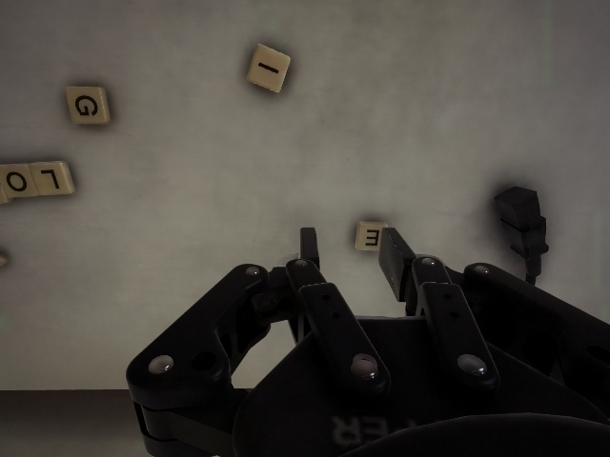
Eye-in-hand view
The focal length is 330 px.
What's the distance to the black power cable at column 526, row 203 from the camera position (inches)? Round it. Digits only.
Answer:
7
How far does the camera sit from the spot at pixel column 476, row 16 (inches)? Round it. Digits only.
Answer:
7
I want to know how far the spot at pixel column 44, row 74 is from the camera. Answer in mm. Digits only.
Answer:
178
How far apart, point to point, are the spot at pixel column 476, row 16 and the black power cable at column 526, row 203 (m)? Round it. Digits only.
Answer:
0.11
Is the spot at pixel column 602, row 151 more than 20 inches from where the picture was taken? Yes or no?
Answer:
No.
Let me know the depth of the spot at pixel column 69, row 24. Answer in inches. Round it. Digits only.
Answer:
7
